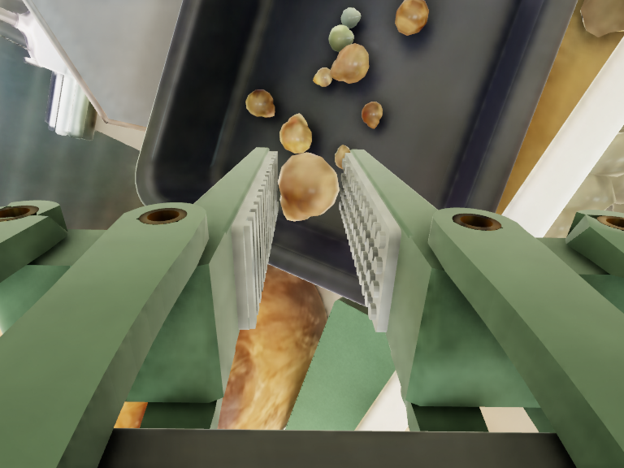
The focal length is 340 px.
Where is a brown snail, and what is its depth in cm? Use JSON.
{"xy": [409, 20], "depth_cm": 21.9}
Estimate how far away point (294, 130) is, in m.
0.245
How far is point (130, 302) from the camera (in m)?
0.028
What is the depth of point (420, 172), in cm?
23.0
